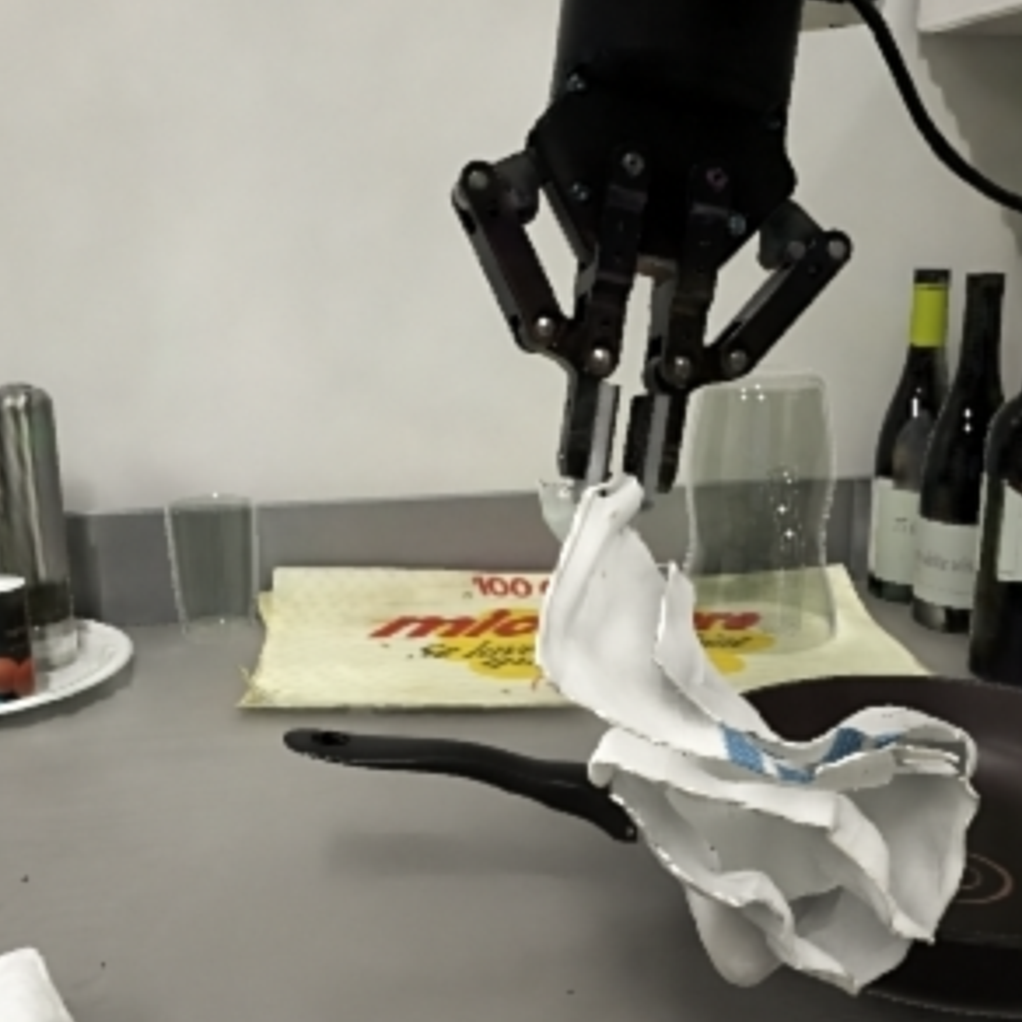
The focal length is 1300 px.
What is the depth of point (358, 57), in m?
1.061
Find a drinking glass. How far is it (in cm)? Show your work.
Location: (215, 579)
Opposite edges: (210, 494), (210, 643)
Span in pixels = 643 − 494 = 149 px
Real span ≈ 12.9 cm
Depth = focal length × real span ÷ span in pixels = 1300 × 12.9 ÷ 149 = 112.6 cm
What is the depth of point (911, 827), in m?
0.396
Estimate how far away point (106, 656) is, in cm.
100.2
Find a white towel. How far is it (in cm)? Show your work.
Location: (841, 824)
Opposite edges: (539, 621), (937, 926)
Span in pixels = √((937 − 539)² + (926 − 621)²) = 501 px
Real span ≈ 15.1 cm
Depth = focal length × real span ÷ span in pixels = 1300 × 15.1 ÷ 501 = 39.2 cm
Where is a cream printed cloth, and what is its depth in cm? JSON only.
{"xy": [491, 645], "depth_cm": 104.5}
